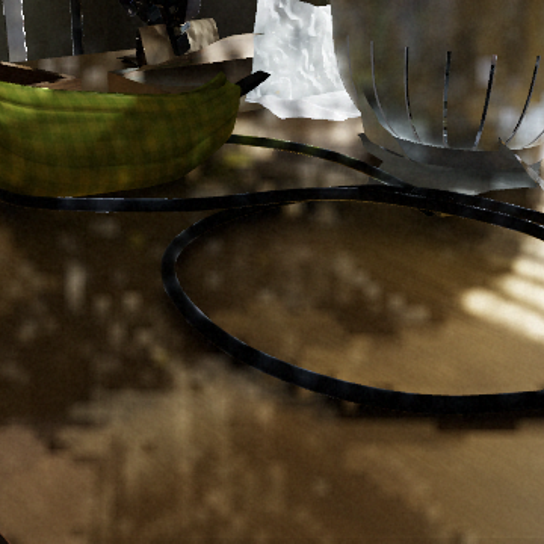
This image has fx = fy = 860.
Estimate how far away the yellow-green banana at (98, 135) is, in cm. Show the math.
Physical size ≈ 6.8 cm
Opposite edges: (98, 90), (99, 193)
Apparent size = √((99 - 98)² + (193 - 90)²) = 103 px
Depth = focal length × physical size / apparent size = 860 × 6.8 / 103 = 56.8 cm
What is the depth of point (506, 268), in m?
0.467
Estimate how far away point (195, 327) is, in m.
0.385
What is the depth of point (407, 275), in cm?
45.4
